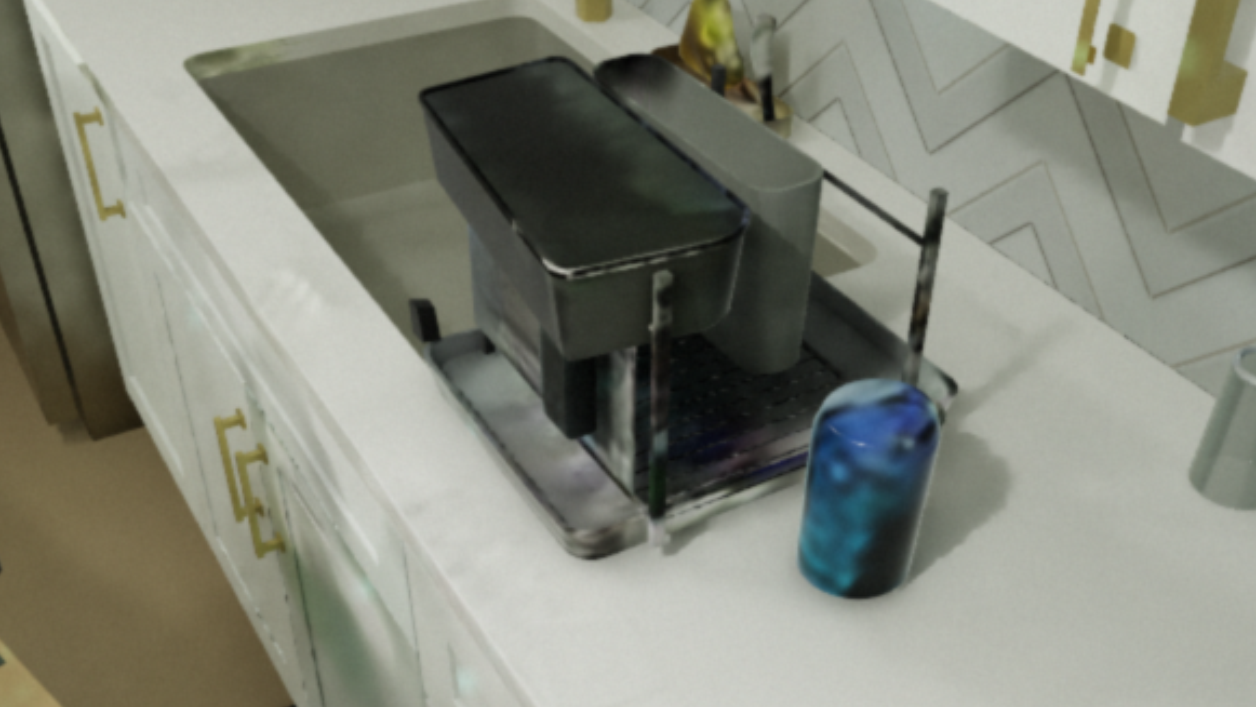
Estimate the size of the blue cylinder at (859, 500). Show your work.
Actual size ≈ 15.3 cm
Edges: (838, 596), (888, 378)
Size in the image = sqrt((888 - 838)^2 + (596 - 378)^2) = 224 px
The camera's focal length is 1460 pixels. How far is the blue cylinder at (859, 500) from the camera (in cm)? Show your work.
Distance from the camera = focal length * actual size / size in the image = 1460 * 15.3 / 224 = 99.7 cm
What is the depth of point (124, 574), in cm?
235.1
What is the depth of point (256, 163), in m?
1.492
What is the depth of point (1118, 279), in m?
1.261
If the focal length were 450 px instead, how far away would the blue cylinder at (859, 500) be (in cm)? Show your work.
Distance from the camera = focal length * actual size / size in the image = 450 * 15.3 / 224 = 30.7 cm
